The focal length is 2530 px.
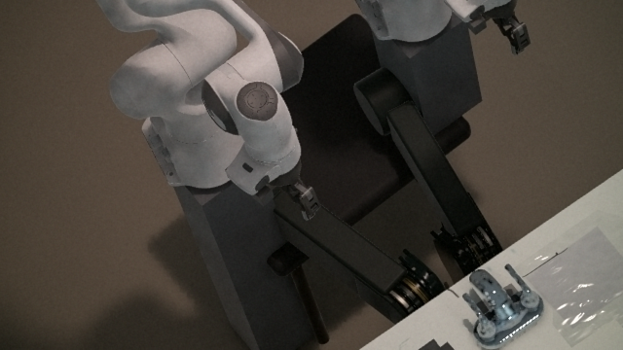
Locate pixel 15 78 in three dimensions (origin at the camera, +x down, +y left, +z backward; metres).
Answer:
(-0.227, 0.695, -5.934)

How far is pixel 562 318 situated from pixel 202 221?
770 mm

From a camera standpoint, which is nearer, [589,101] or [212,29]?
[212,29]

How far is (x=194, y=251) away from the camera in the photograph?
18.449ft

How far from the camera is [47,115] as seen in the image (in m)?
5.868

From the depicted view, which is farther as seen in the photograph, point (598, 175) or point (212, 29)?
point (598, 175)

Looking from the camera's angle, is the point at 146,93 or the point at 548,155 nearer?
the point at 146,93

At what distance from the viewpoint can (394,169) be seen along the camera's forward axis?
5.161 m

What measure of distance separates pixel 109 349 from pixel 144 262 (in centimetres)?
22.3

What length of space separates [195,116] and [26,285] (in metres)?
1.159

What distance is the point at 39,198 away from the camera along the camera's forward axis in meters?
5.757

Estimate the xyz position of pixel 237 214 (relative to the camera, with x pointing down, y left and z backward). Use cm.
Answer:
(7.7, 14.5, -492.6)

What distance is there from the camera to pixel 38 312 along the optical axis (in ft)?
18.400

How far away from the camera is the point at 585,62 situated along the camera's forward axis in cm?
570.7

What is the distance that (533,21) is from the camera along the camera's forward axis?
5.783 meters

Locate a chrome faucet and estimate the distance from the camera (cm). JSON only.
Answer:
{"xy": [529, 302], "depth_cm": 456.2}

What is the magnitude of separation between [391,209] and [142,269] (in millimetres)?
569

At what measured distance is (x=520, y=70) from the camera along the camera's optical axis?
572.4 centimetres
